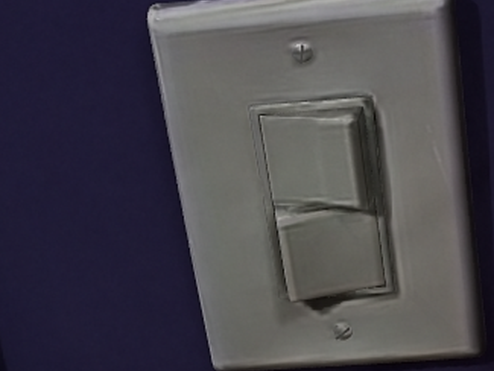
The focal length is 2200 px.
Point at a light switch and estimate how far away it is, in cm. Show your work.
Position in the image: (382, 37)
Opposite edges: (179, 192), (469, 166)
Apparent size = sqrt((469 - 179)^2 + (192 - 166)^2) = 291 px
Physical size ≈ 8.0 cm
Depth = focal length * physical size / apparent size = 2200 * 8.0 / 291 = 60.5 cm
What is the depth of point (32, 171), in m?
0.618
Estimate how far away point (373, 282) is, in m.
0.622
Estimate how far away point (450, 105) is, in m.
0.587
